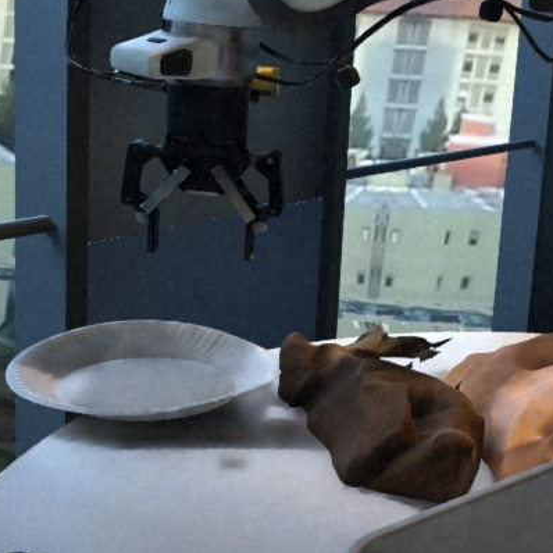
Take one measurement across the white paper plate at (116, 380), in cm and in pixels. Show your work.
Actual size ≈ 22.2 cm
Opposite edges: (6, 370), (278, 370)
Size in the image = 278 - 6 = 272 px
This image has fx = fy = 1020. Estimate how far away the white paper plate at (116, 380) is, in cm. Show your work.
Depth = focal length × actual size / size in the image = 1020 × 22.2 / 272 = 83.2 cm
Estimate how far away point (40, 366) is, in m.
0.870
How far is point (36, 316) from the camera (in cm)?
219.9
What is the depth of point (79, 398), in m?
0.830
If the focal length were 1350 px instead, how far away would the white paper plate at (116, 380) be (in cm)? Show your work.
Depth = focal length × actual size / size in the image = 1350 × 22.2 / 272 = 110.2 cm
